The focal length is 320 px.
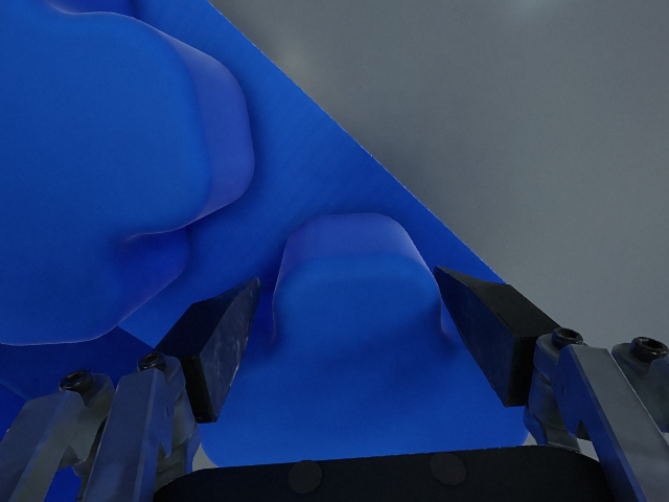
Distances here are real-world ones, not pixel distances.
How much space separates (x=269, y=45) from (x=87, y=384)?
269mm

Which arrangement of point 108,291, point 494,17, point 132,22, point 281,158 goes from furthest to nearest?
point 494,17
point 281,158
point 108,291
point 132,22

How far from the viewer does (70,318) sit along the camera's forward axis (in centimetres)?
10.3

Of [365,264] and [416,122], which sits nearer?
[365,264]

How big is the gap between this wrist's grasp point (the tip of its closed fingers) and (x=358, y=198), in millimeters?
35

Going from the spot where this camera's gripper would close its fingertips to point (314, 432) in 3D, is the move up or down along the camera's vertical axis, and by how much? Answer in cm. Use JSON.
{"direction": "down", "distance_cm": 5.9}

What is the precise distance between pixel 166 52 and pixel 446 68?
0.803 feet

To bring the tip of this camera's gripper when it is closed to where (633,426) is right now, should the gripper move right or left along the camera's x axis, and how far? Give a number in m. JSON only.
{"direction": "right", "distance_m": 0.033}

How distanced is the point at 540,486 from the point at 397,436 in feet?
0.301

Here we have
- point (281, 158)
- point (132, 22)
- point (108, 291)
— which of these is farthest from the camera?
point (281, 158)

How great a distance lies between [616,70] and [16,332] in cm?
41.0

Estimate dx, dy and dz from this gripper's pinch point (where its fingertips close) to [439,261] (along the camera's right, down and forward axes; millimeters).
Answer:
(46, -5, 19)

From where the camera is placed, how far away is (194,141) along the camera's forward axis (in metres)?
0.087

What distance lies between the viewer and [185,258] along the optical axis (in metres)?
0.149

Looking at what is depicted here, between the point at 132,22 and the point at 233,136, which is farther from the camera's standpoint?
the point at 233,136

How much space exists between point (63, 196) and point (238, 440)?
102 millimetres

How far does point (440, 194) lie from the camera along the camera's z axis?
0.965ft

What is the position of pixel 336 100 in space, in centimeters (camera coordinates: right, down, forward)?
(0.1, -12.6, 26.7)

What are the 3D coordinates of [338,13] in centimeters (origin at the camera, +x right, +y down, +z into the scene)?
(0.3, -18.4, 24.6)

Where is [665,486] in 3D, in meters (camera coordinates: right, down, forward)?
(0.035, 0.025, 0.033)

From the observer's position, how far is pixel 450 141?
279 mm

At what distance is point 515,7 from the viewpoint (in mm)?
246

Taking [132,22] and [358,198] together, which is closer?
[132,22]

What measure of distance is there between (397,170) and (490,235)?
113 mm

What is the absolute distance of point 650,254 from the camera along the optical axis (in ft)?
1.038

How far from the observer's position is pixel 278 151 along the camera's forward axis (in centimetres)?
13.7

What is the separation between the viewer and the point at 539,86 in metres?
0.264
